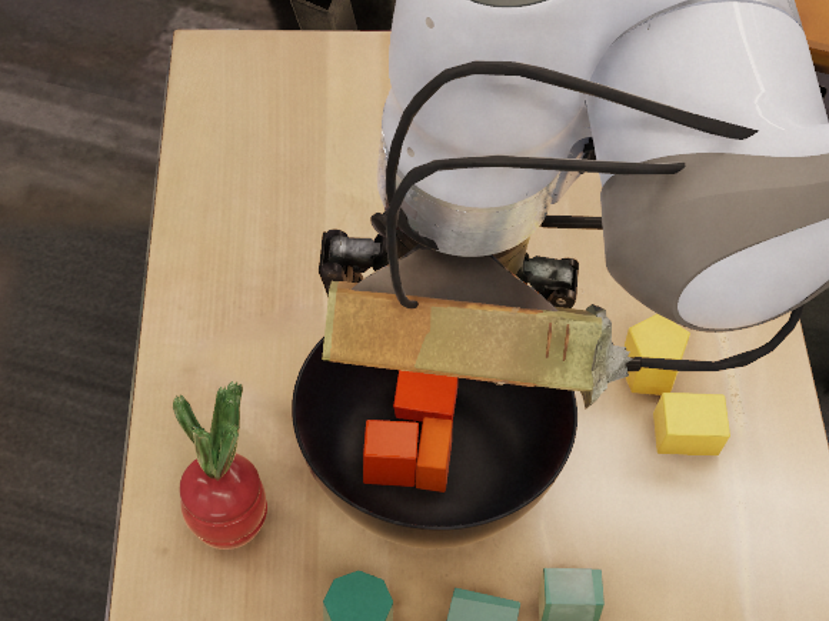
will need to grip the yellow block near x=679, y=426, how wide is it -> approx. 1.9 in
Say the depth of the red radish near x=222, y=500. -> approx. 32.9 in
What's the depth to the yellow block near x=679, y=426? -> approx. 35.2 in
